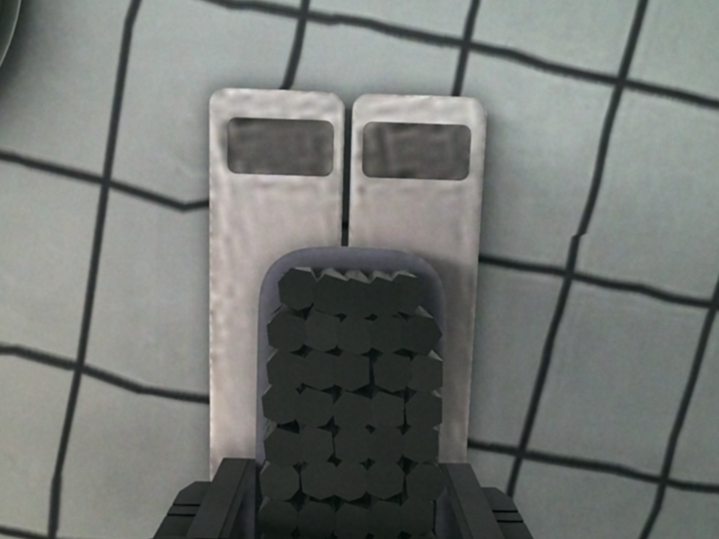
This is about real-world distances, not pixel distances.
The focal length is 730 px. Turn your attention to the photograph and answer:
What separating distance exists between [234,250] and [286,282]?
0.145 feet

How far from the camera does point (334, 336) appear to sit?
12.0 centimetres

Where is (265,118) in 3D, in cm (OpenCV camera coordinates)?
(-2.0, -3.2, 15.5)

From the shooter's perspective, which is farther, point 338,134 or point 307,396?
point 338,134

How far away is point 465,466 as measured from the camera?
0.478 ft

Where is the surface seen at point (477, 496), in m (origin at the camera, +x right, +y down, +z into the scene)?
(0.021, 0.041, 0.132)

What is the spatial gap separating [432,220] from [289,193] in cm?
3.1

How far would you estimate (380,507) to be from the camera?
122 mm

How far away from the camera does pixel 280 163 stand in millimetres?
156

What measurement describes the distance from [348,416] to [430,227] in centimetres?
5.4

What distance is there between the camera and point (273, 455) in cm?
12.1

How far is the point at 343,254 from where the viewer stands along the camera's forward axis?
0.141m

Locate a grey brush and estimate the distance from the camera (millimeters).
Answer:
[348, 383], 120 millimeters

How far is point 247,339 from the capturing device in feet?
0.534

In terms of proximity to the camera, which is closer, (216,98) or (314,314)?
(314,314)

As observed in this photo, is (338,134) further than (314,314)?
Yes

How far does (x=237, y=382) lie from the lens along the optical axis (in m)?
0.164
